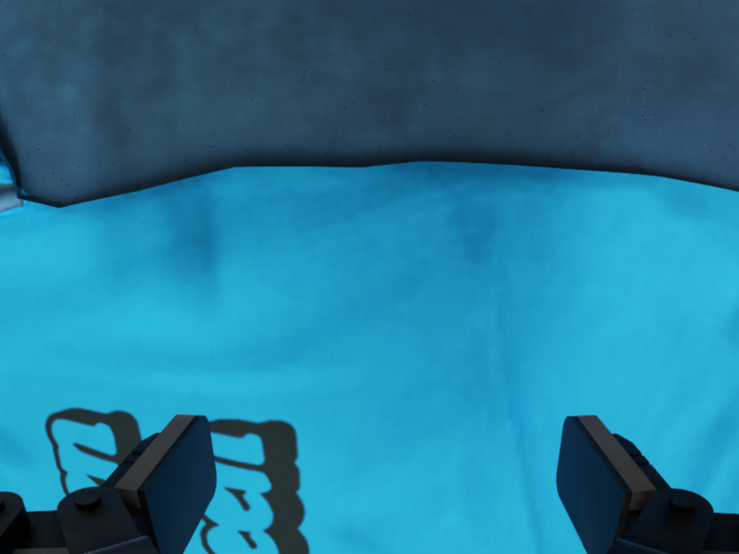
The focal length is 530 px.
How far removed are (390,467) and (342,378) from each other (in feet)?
0.136

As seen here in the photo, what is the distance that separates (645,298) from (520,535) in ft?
0.357

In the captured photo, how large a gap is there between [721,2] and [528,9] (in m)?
0.088

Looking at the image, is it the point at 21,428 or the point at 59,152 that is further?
the point at 21,428

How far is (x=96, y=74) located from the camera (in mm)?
185

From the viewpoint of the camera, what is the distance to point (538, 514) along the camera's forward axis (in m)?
0.199

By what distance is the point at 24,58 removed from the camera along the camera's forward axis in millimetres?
184

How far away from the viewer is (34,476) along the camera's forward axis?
0.212 metres

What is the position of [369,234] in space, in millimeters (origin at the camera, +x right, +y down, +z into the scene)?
(0, -14, 183)

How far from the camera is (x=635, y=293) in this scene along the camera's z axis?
185 mm

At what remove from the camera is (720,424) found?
19.2 centimetres

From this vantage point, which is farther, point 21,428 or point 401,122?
point 21,428

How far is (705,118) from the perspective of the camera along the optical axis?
6.93 inches

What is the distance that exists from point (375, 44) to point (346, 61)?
0.040 feet

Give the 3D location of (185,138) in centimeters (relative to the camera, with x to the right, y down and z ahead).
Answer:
(-6.9, -5.3, 18.8)

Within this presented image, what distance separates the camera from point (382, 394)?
19.8cm

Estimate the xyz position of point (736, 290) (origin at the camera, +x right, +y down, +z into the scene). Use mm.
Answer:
(152, 3, 183)

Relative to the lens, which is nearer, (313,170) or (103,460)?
(313,170)

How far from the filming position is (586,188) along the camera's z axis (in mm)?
176

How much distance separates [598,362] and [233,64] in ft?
0.589
